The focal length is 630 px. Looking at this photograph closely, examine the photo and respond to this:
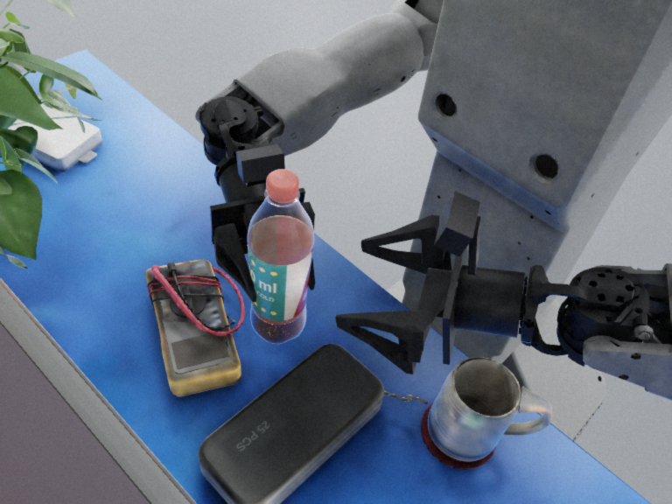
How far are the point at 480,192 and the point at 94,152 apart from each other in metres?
0.608

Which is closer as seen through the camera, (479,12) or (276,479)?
(479,12)

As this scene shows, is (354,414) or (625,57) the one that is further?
(354,414)

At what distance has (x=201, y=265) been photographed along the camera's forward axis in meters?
0.807

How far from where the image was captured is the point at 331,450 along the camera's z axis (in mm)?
680

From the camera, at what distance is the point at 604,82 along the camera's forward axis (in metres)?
0.502

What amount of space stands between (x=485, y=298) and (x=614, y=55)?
0.705 feet

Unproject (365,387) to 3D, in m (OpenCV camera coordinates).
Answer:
(0.034, 0.154, 0.718)

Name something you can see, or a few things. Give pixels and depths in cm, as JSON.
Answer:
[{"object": "red round coaster", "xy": [444, 457], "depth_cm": 71.1}, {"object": "green plant", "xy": [20, 200], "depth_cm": 73.5}, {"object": "clear plastic bottle", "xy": [285, 300], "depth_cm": 62.9}, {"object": "dark grey case", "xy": [325, 402], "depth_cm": 70.2}]

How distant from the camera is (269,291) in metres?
0.617

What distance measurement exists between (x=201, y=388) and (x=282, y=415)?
10.7cm

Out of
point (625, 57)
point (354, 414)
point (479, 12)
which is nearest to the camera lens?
point (625, 57)

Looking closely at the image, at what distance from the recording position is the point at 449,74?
0.609 m

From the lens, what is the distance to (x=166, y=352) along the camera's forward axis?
2.387 feet

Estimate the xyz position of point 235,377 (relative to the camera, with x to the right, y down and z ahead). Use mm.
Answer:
(-117, 147, 733)

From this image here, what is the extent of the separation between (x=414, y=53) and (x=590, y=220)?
1.067 ft

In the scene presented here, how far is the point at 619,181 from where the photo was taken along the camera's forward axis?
2.433 ft

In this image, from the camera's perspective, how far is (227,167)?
2.264 feet
